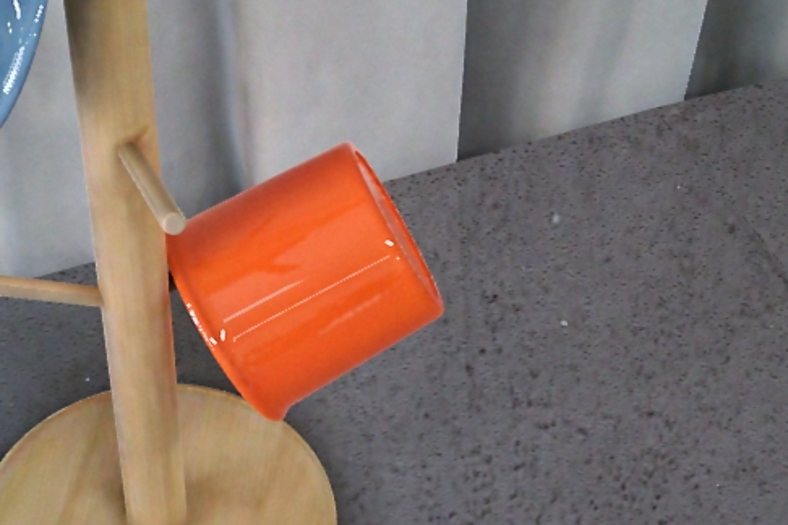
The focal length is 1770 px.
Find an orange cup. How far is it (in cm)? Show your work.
Location: (351, 256)
Edge pixels: (251, 188), (353, 367)
Size in pixels = √((353 − 251)² + (367 − 188)²) = 206 px
Real size ≈ 6.5 cm
Depth = focal length × real size ÷ size in pixels = 1770 × 6.5 ÷ 206 = 55.8 cm
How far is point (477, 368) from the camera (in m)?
0.73
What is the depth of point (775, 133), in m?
0.84
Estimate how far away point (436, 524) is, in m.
0.68
